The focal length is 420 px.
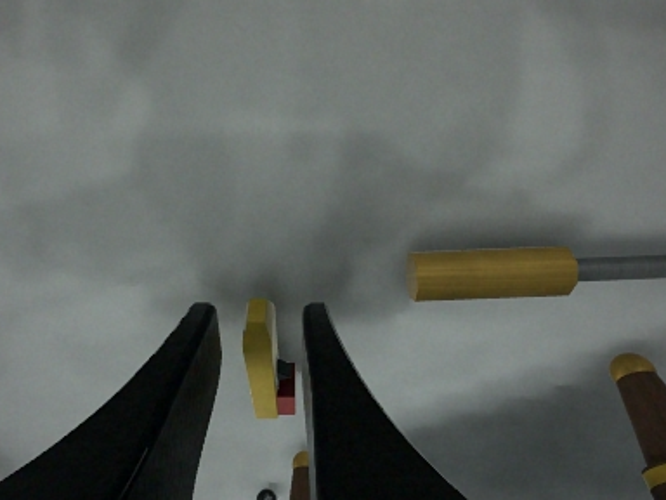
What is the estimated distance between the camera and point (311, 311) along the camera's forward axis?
111mm

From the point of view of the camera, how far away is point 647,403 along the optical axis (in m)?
0.138

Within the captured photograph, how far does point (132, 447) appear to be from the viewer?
2.61 inches

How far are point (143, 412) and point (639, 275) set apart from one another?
0.116 m

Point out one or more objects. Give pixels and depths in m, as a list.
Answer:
- long yellow block [264,375]: 0.125 m
- pin [483,278]: 0.103 m

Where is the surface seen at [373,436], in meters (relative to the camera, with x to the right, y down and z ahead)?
(0.007, 0.032, 0.072)

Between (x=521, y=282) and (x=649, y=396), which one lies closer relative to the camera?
(x=521, y=282)

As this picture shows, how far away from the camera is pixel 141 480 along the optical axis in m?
0.063

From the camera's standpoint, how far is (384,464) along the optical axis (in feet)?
0.217

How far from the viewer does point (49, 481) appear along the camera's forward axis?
58 millimetres

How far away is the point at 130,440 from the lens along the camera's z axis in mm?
68

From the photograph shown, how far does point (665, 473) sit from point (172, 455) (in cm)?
13.3

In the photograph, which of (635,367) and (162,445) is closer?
(162,445)

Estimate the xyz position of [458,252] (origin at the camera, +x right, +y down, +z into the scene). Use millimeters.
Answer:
(30, 1, 106)

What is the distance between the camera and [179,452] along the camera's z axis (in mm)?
84

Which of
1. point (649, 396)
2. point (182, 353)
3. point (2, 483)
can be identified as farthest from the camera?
point (649, 396)

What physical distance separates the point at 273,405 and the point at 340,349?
0.058 meters

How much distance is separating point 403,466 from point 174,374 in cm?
4.8
